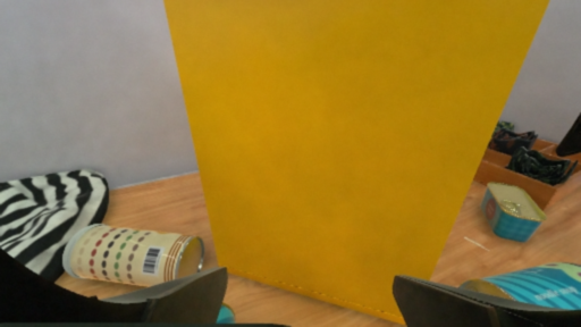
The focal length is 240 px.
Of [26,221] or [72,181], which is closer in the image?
[26,221]

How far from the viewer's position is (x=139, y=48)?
0.444 m

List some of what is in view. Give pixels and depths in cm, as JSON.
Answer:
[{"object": "gold-lidded sardine can", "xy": [497, 209], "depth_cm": 38.3}]

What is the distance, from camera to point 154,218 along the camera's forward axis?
419 millimetres

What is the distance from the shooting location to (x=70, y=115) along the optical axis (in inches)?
17.42

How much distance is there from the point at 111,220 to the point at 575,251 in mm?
742

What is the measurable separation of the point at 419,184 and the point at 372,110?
0.229 ft

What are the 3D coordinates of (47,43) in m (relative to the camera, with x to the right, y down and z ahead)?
(-0.399, -0.196, 0.390)

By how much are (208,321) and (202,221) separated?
0.332m

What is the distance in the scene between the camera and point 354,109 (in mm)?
174

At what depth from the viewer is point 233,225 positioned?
27.4 cm

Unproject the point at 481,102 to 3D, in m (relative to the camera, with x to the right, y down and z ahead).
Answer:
(0.120, -0.038, 0.149)

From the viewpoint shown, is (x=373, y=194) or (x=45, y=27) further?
(x=45, y=27)

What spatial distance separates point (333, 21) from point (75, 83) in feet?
1.631

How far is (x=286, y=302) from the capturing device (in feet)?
0.945

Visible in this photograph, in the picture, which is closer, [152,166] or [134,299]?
[134,299]

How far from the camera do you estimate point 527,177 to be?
44.7cm

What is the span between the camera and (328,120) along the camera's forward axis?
0.184 m
